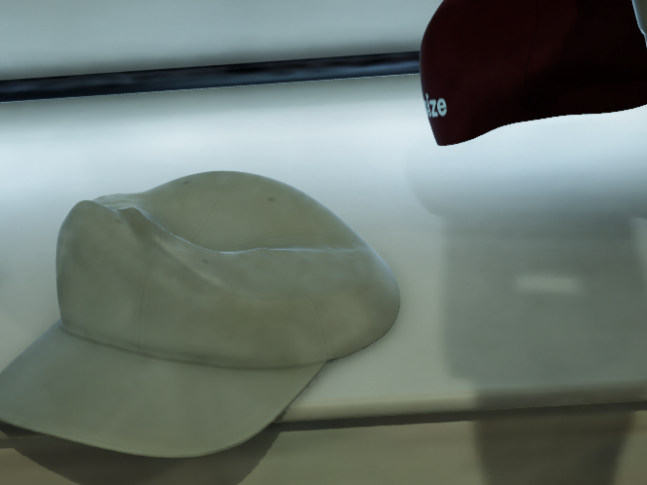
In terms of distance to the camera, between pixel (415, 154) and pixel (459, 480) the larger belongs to pixel (415, 154).
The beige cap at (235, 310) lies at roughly 83.5 centimetres from the camera.
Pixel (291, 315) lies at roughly 84.8 centimetres from the camera.
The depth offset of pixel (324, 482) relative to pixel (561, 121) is -27.0 centimetres.
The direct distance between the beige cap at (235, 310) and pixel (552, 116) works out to 19.7 centimetres.
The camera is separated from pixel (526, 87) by 84.6 centimetres.
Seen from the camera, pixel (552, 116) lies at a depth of 85.3 centimetres.
